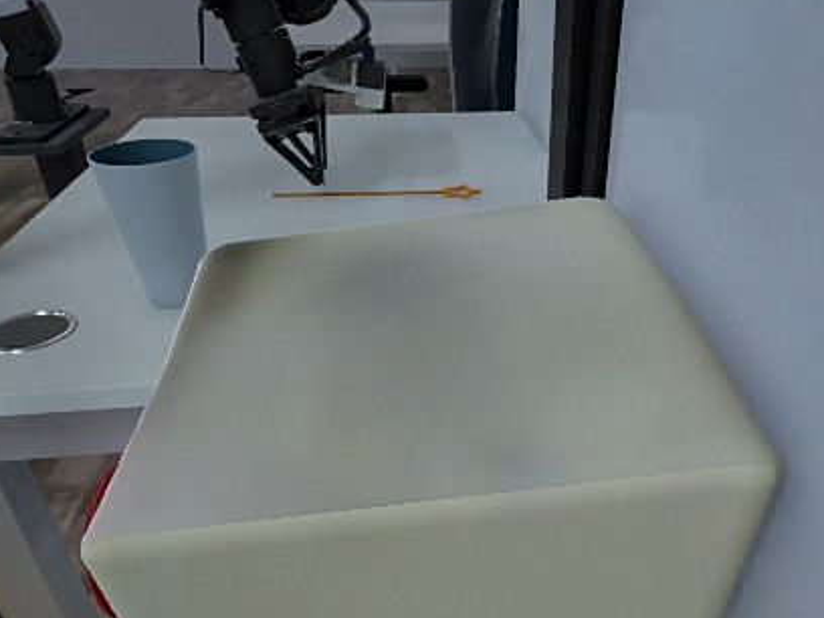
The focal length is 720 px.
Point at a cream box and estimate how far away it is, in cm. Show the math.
Location: (368, 580)
Endpoints: (88, 581), (777, 455)
Size in pixels = sqrt((777 - 88)^2 + (581 - 455)^2) = 700 px
True size: about 9.6 cm
Distance from the camera = focal length * true size / size in pixels = 720 * 9.6 / 700 = 9.9 cm
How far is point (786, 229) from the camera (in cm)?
9.8
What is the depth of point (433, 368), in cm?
11.6
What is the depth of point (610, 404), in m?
0.107
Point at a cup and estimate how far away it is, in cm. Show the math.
Location: (156, 231)
Endpoints: (121, 236), (201, 202)
Size in pixels = sqrt((201 - 121)^2 + (236 - 202)^2) = 87 px
True size: about 6.7 cm
Distance from the camera = focal length * true size / size in pixels = 720 * 6.7 / 87 = 55.4 cm
